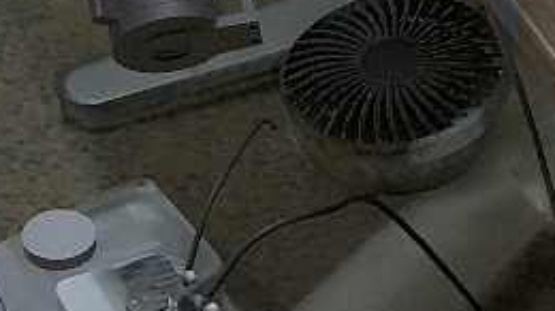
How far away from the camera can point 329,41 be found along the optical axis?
339.0 centimetres

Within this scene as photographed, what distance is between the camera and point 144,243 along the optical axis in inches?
123.45

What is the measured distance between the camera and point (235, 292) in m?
3.264

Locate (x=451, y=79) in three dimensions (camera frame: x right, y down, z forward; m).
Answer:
(0.154, -0.067, 3.330)

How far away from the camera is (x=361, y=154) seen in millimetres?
3304

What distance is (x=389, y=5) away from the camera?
342.3 cm

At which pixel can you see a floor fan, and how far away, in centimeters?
(353, 116), 335.4 centimeters

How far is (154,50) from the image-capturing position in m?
2.076

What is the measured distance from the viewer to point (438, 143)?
3298 mm

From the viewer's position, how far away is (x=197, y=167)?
339.0cm
